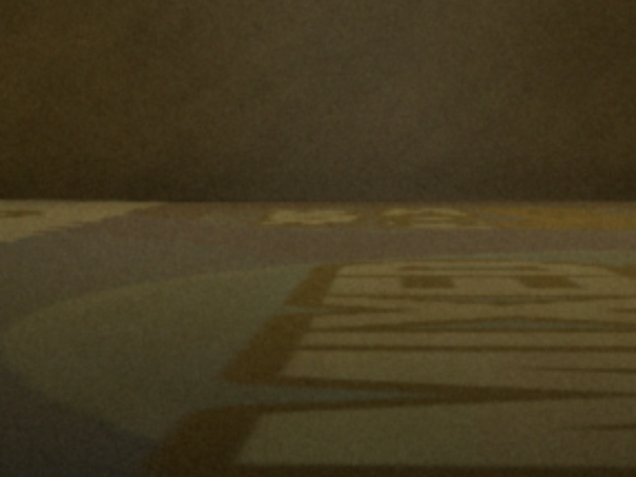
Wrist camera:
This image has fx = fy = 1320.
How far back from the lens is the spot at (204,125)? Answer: 228mm
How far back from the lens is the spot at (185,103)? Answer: 228mm
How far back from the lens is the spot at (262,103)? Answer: 228mm
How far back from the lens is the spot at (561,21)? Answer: 224mm
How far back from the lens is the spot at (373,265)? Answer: 89mm
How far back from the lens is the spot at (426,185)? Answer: 227mm
